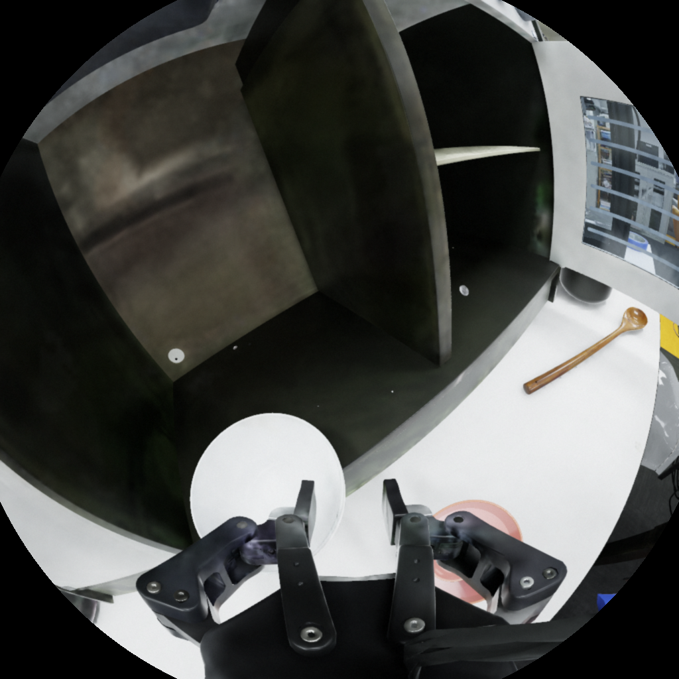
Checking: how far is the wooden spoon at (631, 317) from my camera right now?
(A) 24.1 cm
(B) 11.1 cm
A
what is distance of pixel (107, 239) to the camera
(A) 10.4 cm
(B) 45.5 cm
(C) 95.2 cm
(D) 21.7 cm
D
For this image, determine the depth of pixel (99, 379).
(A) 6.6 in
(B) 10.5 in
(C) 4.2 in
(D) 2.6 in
A
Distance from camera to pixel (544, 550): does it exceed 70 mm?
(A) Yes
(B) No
A
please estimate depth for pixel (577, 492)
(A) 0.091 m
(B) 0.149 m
B
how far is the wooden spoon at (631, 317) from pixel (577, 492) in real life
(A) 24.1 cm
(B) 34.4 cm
B
